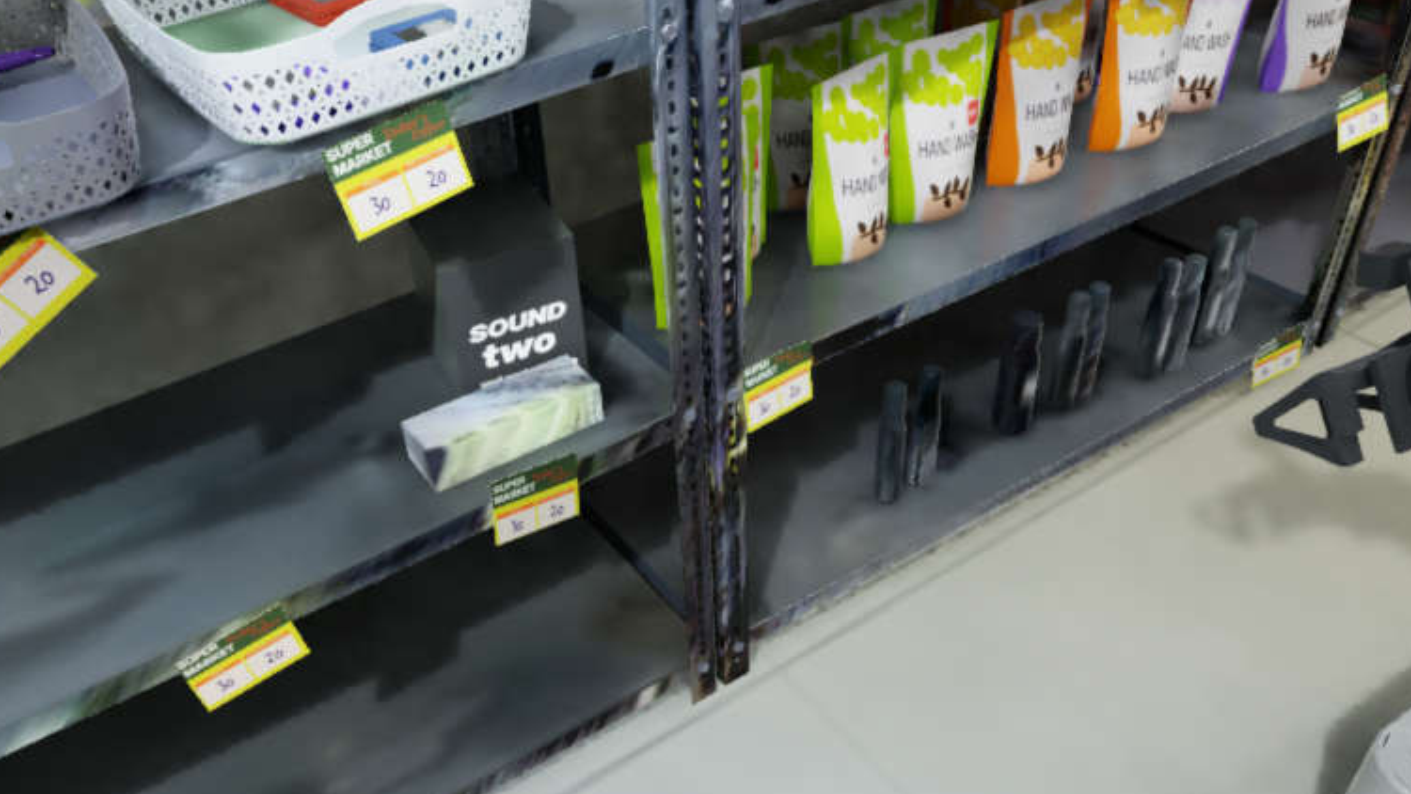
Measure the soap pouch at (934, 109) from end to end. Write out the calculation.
Actual span ≈ 21.6 cm
Edge pixels: (916, 223), (947, 32)
Span in the image = √((947 - 916)² + (223 - 32)²) = 193 px
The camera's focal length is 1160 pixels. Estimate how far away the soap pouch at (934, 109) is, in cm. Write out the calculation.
Depth = focal length × actual span / span in the image = 1160 × 21.6 / 193 = 129.8 cm
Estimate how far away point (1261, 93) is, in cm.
156.6
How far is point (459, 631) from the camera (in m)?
1.46
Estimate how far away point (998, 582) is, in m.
1.54
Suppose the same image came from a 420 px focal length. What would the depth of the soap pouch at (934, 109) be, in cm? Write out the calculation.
Depth = focal length × actual span / span in the image = 420 × 21.6 / 193 = 47.0 cm
